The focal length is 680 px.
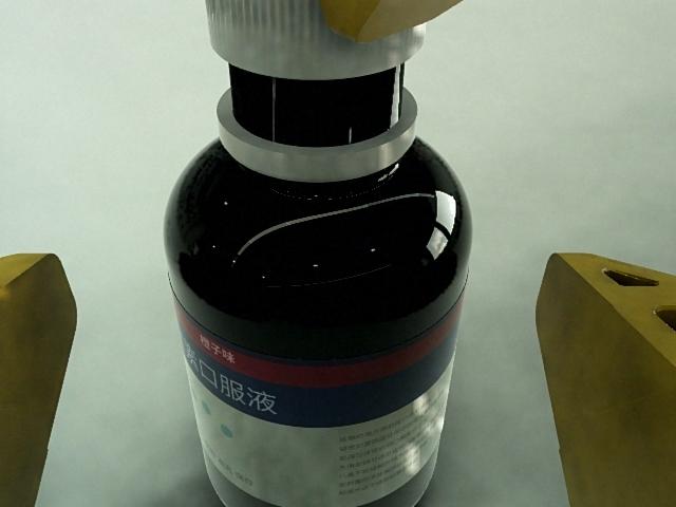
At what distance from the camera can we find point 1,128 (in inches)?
9.76

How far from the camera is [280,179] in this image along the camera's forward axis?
3.46 inches

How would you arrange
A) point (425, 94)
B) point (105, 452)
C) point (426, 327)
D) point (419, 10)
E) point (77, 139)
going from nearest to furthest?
point (419, 10)
point (426, 327)
point (105, 452)
point (77, 139)
point (425, 94)

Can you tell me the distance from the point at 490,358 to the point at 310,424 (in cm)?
7.4

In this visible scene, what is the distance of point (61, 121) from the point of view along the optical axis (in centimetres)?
25.2

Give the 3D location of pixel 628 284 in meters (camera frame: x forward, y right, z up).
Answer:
(0.090, 0.039, -0.004)

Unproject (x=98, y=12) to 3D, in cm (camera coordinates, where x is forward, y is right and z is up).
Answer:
(34.4, -12.1, 12.2)

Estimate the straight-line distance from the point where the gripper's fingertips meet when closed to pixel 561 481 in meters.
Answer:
0.072

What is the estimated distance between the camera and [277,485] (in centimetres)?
11.1

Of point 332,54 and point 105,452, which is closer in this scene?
point 332,54

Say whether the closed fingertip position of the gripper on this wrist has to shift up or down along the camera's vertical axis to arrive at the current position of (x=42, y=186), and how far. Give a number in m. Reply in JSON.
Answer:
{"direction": "up", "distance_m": 0.026}

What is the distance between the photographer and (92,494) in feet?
0.435

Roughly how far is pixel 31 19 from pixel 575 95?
25.9 cm

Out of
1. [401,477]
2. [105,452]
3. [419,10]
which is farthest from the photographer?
[105,452]

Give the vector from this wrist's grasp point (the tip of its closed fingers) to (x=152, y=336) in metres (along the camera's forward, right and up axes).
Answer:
(0.062, -0.040, -0.016)

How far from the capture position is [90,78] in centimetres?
28.2

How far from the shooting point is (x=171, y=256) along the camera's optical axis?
9.6 centimetres

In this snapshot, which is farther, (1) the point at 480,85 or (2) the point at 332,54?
(1) the point at 480,85

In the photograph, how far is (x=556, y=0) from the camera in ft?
1.191

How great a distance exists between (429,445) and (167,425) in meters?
0.059

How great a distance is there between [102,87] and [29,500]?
0.705 feet

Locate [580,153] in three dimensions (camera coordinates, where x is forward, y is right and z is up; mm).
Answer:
(237, 85, 35)

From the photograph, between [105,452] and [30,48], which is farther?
[30,48]

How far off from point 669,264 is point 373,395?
0.128 meters

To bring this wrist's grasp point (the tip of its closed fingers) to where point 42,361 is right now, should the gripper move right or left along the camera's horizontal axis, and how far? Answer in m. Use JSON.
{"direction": "left", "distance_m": 0.037}

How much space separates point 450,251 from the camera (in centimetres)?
9.3

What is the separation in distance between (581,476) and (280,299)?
4.7 cm
